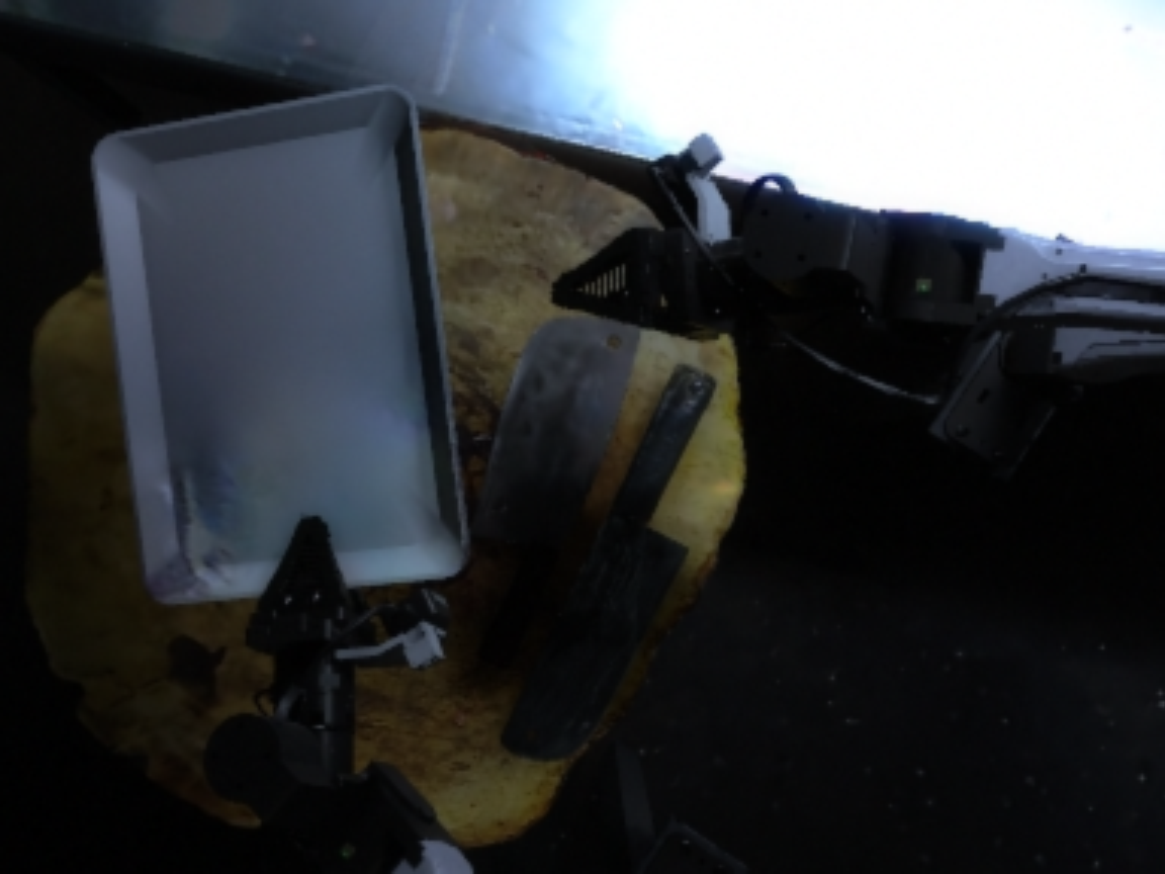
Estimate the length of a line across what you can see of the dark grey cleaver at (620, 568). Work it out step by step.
Real span ≈ 7.8 cm
Edge pixels: (588, 553), (666, 590)
Span in the image = sqrt((666 - 588)^2 + (590 - 553)^2) = 86 px
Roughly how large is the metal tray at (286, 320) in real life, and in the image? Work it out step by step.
Real span ≈ 30.1 cm
Edge pixels: (250, 109), (300, 518)
Span in the image = sqrt((300 - 250)^2 + (518 - 109)^2) = 412 px
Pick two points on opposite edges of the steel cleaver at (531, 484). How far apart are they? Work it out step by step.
Real span ≈ 9.3 cm
Edge pixels: (485, 469), (584, 503)
Span in the image = sqrt((584 - 485)^2 + (503 - 469)^2) = 105 px
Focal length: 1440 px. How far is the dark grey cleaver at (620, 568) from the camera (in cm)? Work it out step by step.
Depth = focal length * real span / span in the image = 1440 * 7.8 / 86 = 130.6 cm
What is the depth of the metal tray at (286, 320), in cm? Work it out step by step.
Depth = focal length * real span / span in the image = 1440 * 30.1 / 412 = 105.2 cm
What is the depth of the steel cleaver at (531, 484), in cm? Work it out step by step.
Depth = focal length * real span / span in the image = 1440 * 9.3 / 105 = 127.5 cm
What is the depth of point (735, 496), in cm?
128.5
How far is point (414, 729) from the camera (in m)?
1.270
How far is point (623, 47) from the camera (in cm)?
130.1
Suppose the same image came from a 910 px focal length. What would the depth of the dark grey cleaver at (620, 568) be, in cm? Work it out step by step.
Depth = focal length * real span / span in the image = 910 * 7.8 / 86 = 82.5 cm
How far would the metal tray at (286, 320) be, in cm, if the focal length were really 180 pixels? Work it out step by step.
Depth = focal length * real span / span in the image = 180 * 30.1 / 412 = 13.2 cm
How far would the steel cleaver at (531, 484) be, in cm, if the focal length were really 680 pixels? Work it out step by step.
Depth = focal length * real span / span in the image = 680 * 9.3 / 105 = 60.2 cm
